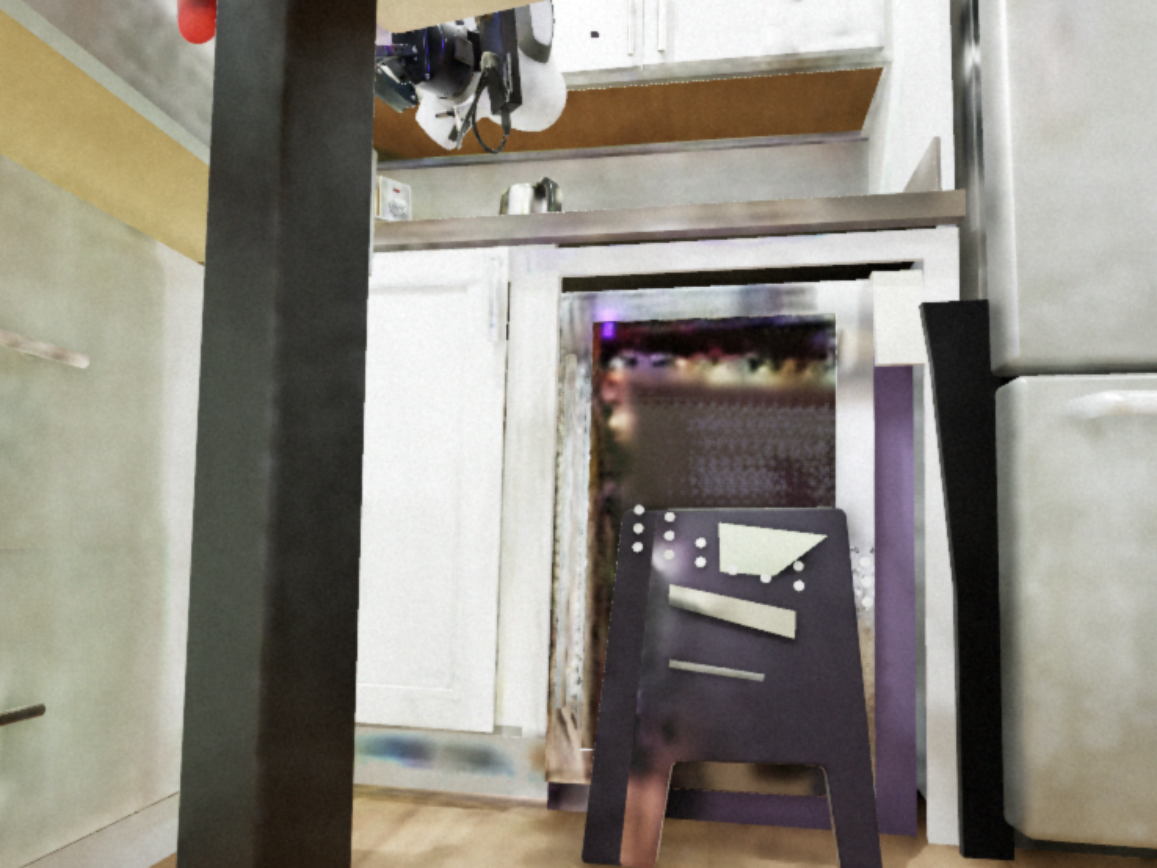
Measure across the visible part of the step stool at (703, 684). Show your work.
Physical span: about 33.9 cm
Opposite edges: (603, 678), (865, 696)
Span in pixels = sqrt((865 - 603)^2 + (696 - 678)^2) = 263 px
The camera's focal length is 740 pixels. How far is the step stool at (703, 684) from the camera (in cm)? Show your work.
Depth = focal length * physical span / span in pixels = 740 * 33.9 / 263 = 95.4 cm
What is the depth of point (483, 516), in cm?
112.7
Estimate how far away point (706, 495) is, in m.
1.099
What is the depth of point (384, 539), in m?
1.158
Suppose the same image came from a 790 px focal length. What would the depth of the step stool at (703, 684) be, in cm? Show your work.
Depth = focal length * physical span / span in pixels = 790 * 33.9 / 263 = 101.8 cm
